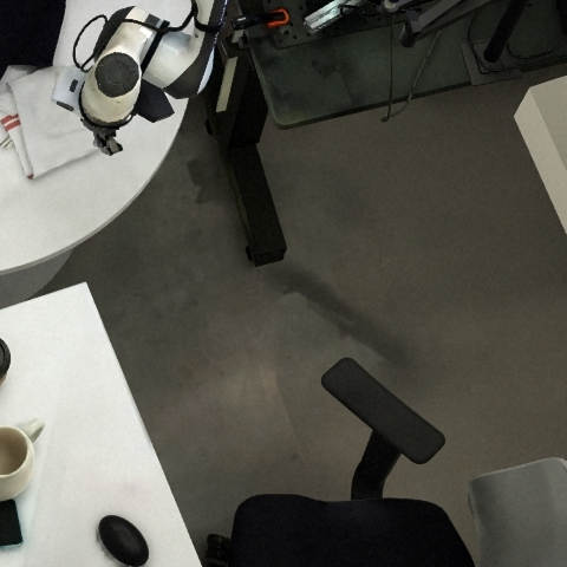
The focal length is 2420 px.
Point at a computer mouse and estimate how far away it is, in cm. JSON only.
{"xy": [132, 553], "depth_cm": 397.8}
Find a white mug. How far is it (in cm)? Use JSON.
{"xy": [2, 453], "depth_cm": 404.8}
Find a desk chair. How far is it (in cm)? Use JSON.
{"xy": [402, 429], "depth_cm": 413.9}
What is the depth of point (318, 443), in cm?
485.9
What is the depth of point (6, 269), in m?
4.157
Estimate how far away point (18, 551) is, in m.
3.997
